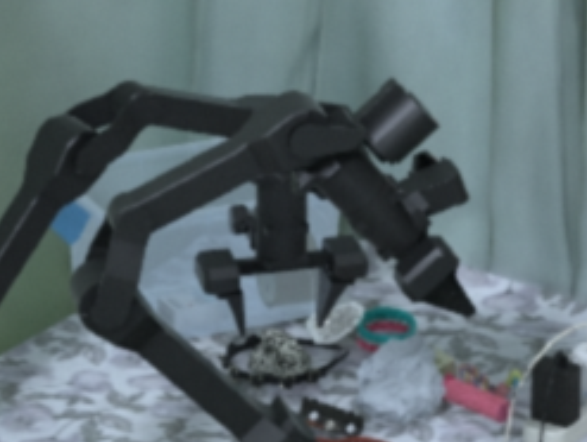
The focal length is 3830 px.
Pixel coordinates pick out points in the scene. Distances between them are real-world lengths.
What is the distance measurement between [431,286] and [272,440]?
238 millimetres

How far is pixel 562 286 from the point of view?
4.477m

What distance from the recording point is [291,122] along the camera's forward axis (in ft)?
12.046

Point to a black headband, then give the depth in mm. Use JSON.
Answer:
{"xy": [253, 338], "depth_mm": 4365}

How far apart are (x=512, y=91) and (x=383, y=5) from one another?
0.189 metres

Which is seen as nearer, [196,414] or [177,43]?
[196,414]

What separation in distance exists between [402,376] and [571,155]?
38.3cm

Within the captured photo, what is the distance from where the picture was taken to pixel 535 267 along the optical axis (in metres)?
4.489

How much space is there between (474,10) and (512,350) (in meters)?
0.400

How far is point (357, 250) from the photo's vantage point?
4257 millimetres

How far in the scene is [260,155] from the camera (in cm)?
368.6

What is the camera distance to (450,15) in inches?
174.77

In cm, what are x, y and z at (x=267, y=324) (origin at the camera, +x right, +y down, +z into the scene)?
(-3.0, 12.0, 443.7)

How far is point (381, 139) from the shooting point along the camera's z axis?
3.704 metres

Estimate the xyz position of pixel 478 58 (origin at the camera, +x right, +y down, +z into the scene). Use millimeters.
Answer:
(216, -190, 4461)

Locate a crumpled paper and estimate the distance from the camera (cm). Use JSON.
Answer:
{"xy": [395, 386], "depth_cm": 416.8}

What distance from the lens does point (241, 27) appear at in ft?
14.934

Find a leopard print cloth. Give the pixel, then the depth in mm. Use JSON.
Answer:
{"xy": [286, 355], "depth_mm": 4271}

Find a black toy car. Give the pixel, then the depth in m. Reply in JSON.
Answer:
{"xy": [324, 417], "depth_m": 4.137}
